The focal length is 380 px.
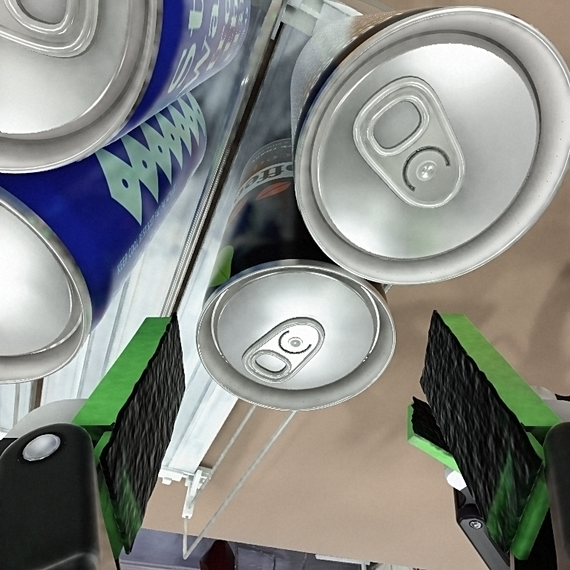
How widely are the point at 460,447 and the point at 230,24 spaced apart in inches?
4.68

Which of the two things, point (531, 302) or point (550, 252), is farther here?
point (531, 302)

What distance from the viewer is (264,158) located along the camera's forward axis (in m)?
0.158

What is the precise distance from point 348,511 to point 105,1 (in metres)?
0.478

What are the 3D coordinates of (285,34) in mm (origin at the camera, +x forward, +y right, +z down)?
(159, 0, -105)

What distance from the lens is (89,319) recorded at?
0.074 m

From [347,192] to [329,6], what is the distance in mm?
120

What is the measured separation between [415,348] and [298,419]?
0.393 ft

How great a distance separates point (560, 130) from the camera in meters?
0.070

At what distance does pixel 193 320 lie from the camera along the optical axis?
0.249m

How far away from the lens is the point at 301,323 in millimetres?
96

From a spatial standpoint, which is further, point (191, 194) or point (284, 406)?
point (191, 194)

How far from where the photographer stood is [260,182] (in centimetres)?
13.4

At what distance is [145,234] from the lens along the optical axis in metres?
0.101

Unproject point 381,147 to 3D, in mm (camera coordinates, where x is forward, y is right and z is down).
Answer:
(72, 18, -26)

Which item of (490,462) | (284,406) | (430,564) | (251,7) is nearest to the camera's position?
(490,462)

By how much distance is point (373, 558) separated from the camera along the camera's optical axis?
19.29 inches
